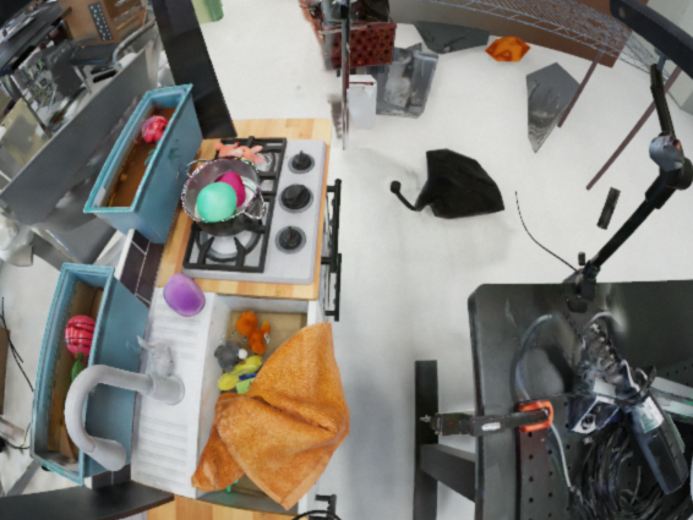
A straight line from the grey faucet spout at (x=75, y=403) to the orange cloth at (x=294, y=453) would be 285 mm long.
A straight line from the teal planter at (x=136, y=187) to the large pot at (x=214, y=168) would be 135 mm long.
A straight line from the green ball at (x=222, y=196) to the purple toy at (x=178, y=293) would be 152 mm long.
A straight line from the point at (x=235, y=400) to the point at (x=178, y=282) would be 187 mm long.
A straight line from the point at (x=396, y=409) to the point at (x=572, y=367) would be 716 mm long.
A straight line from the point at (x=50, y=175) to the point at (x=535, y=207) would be 1575 mm long.
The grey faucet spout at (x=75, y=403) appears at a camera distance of 224 mm.
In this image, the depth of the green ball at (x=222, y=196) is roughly 438 mm.
